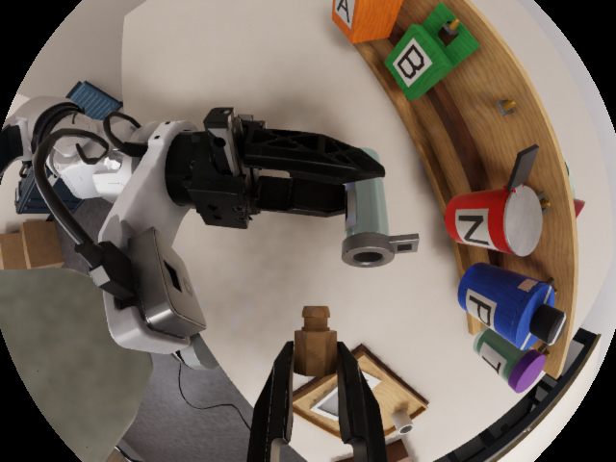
Operator: Report the depth value at the surface at (x=123, y=258).
Robot: approximately 6.1 cm
Operator: Distance to the tin at (x=471, y=215) exceeds distance to the cork at (x=313, y=342) by how much?
Robot: approximately 2.7 cm
Operator: In this photo, does the surface at (x=202, y=371) lie less than 200 cm from the point the shot was taken from?
Robot: yes
